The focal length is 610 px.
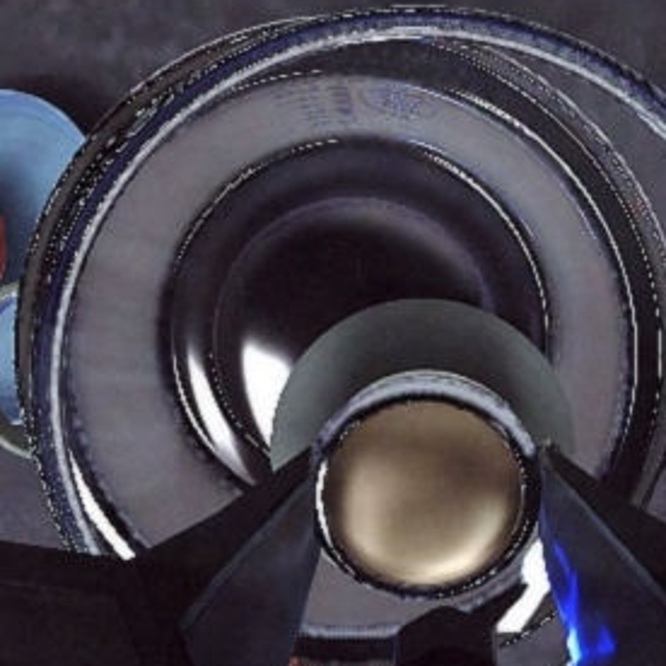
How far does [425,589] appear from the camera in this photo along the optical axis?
110 mm

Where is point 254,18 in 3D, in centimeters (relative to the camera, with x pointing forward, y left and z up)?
(31.5, 5.0, 17.6)

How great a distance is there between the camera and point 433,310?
13.4cm

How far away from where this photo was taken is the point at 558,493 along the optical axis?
10.0 cm

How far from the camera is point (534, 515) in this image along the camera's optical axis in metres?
0.107

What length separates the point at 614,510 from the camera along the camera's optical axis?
3.48 inches

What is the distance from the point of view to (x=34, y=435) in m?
0.175

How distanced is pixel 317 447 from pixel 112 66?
1.011 ft

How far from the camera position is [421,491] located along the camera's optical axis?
0.348ft

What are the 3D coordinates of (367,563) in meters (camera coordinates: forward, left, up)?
(0.111, -0.006, -0.044)

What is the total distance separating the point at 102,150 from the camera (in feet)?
0.656

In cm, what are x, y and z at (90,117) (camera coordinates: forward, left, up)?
(33.1, 14.7, 12.6)

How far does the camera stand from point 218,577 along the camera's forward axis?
0.075 meters
